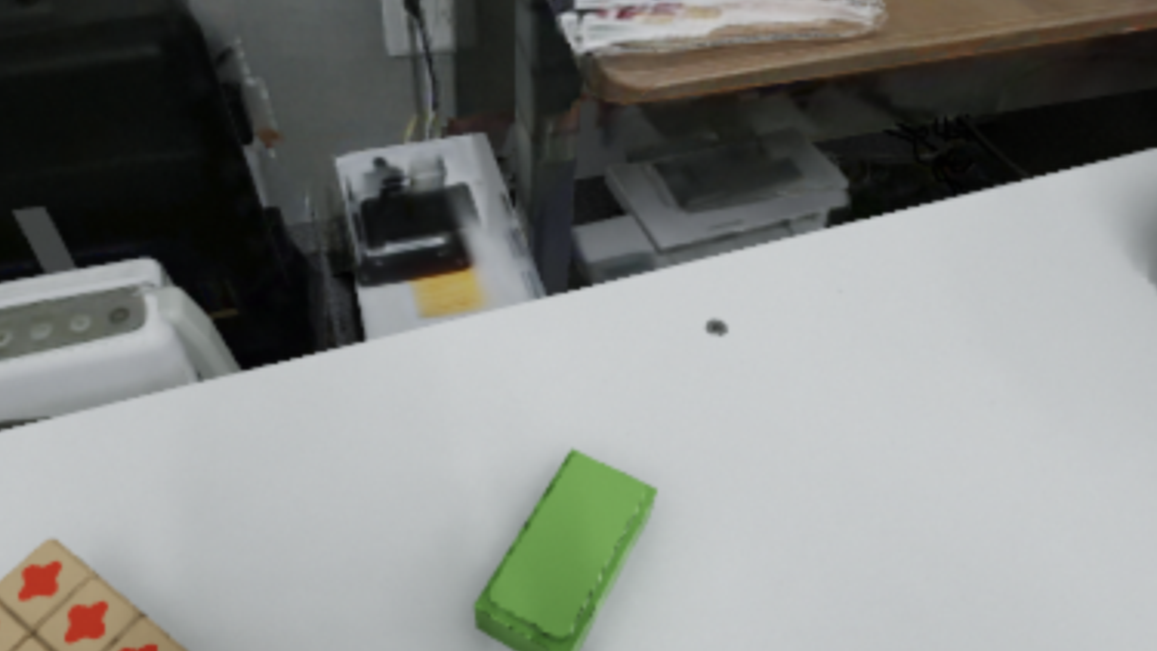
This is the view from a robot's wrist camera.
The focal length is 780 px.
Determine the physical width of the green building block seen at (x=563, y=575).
about 3.3 cm

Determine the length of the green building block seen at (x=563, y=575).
about 6.5 cm

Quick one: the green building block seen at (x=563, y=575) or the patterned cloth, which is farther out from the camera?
the patterned cloth

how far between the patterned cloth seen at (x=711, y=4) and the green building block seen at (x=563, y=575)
about 48.8 cm

